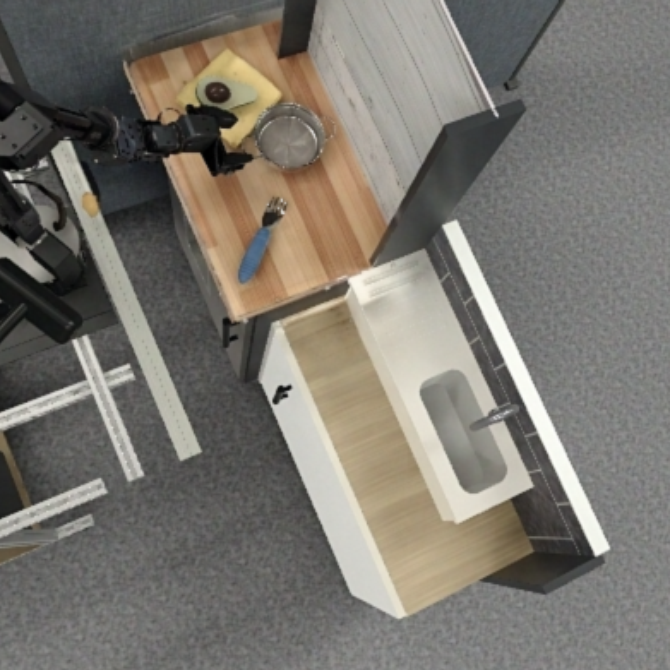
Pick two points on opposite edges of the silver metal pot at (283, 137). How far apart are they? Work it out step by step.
Real span ≈ 10.0 cm
Edges: (258, 115), (318, 157)
Apparent span = √((318 - 258)² + (157 - 115)²) = 73 px
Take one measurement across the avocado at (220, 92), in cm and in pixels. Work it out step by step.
Real span ≈ 7.7 cm
Edges: (197, 87), (253, 101)
Apparent span = √((253 - 197)² + (101 - 87)²) = 58 px
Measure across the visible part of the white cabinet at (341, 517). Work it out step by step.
Real span ≈ 45.4 cm
Edges: (269, 351), (381, 609)
Apparent span = √((381 - 269)² + (609 - 351)²) = 281 px
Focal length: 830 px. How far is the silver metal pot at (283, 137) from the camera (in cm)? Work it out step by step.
Depth = focal length · real span / apparent span = 830 · 10.0 / 73 = 113.7 cm
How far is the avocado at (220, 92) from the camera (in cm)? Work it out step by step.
Depth = focal length · real span / apparent span = 830 · 7.7 / 58 = 110.2 cm
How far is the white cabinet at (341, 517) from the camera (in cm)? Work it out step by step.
Depth = focal length · real span / apparent span = 830 · 45.4 / 281 = 134.1 cm
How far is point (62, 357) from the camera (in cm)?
163.4
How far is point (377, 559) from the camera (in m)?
1.202
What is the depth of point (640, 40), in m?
2.082
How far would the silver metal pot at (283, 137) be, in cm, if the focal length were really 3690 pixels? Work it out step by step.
Depth = focal length · real span / apparent span = 3690 · 10.0 / 73 = 505.5 cm
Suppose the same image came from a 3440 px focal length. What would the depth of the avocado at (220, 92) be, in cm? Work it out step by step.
Depth = focal length · real span / apparent span = 3440 · 7.7 / 58 = 456.7 cm
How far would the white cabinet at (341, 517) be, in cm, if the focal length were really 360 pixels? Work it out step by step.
Depth = focal length · real span / apparent span = 360 · 45.4 / 281 = 58.2 cm
